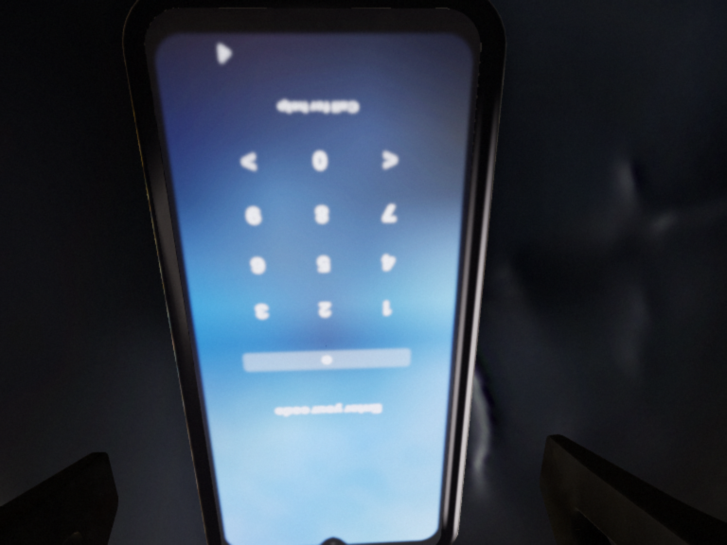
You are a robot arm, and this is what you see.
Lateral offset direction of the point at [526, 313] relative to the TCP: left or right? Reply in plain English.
For the point at [526, 313], it's right.

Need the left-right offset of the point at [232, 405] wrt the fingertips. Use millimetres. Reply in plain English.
It comes to 28mm left.

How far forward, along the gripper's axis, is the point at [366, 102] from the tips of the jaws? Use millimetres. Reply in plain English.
Roughly 35mm.

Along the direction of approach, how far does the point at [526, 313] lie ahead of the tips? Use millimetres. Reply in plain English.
That'd be 46mm.

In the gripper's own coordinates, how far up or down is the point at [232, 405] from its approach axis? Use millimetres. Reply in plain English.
The gripper should go 10mm down.

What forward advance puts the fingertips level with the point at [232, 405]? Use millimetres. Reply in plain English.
Something like 36mm.

